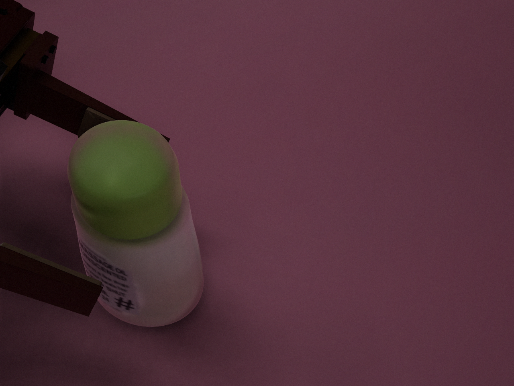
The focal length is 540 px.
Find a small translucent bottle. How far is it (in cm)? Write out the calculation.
Position in the image: (144, 287)
Endpoints: (84, 266), (198, 243)
Apparent size = √((198 − 84)² + (266 − 243)²) = 116 px
Actual size ≈ 5.1 cm
Distance = focal length × actual size ÷ apparent size = 540 × 5.1 ÷ 116 = 23.7 cm
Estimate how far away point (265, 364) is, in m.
0.250
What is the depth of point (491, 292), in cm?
28.1
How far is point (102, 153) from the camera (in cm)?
19.6
